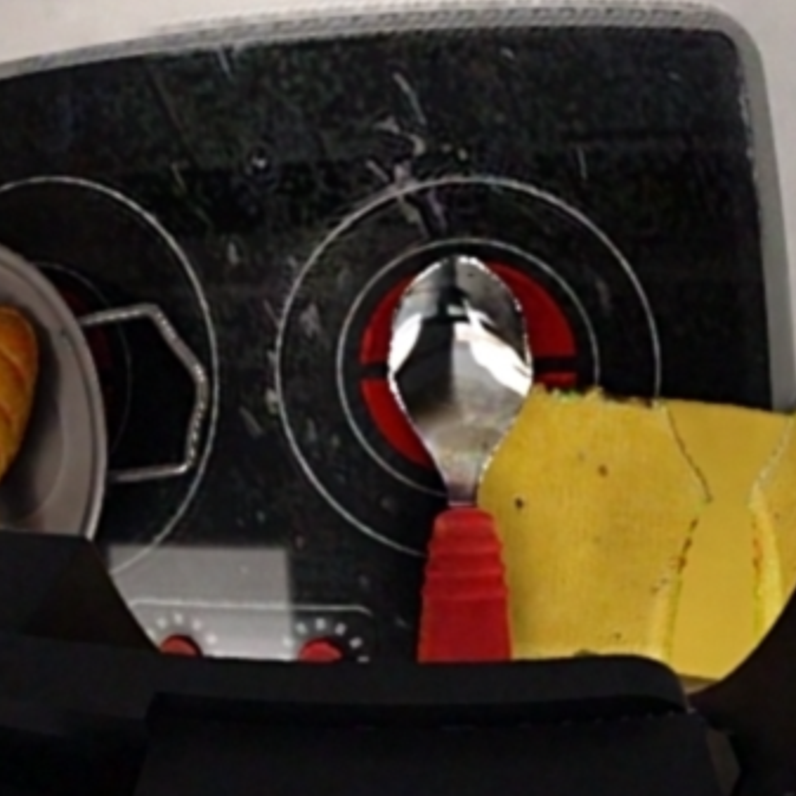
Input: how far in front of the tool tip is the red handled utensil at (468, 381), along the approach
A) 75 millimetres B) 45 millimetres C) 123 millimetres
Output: B
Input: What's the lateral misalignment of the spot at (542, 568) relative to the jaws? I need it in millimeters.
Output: 18 millimetres right.
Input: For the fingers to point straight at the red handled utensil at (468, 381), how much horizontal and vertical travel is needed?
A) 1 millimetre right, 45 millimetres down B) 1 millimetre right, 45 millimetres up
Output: B
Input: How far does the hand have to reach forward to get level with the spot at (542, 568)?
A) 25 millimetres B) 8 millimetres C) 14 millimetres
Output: A
